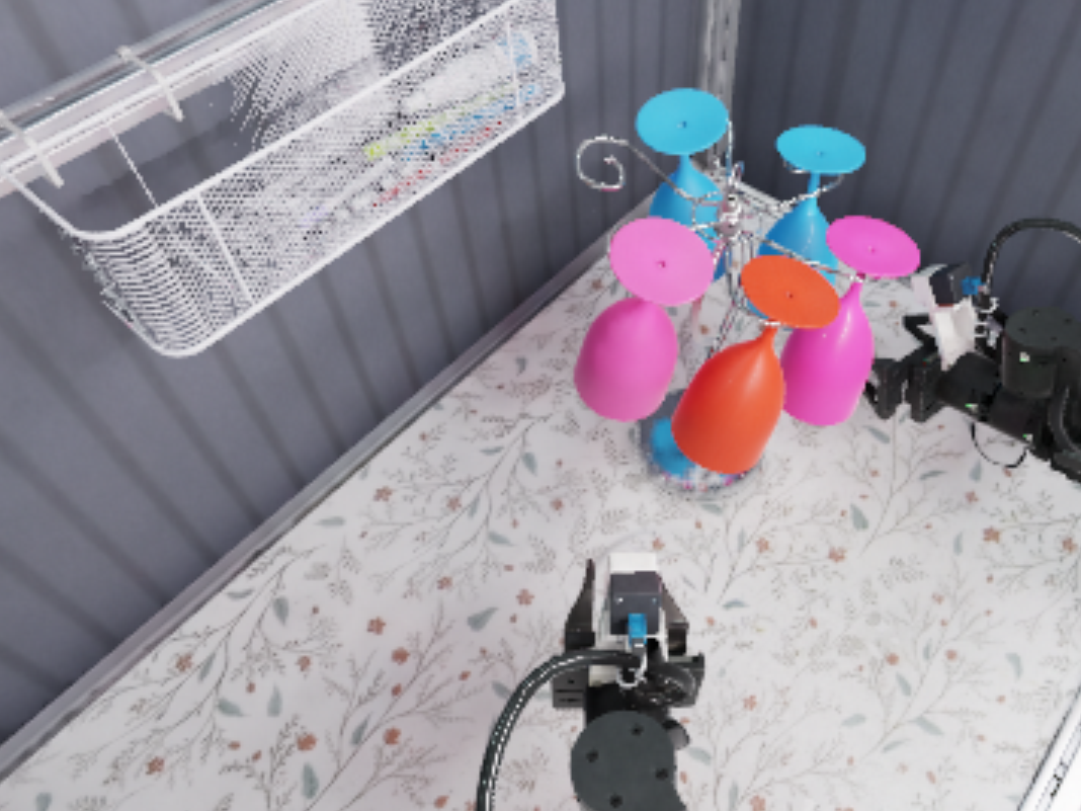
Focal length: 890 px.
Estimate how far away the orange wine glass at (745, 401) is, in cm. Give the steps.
Physical span ≈ 7.4 cm
Edge pixels: (695, 376), (780, 418)
Span in pixels = sqrt((780 - 695)^2 + (418 - 376)^2) = 95 px
Depth = focal length * physical span / span in pixels = 890 * 7.4 / 95 = 69.3 cm
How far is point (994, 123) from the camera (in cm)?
96.9
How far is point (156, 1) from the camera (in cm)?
56.8
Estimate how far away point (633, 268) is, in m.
0.62
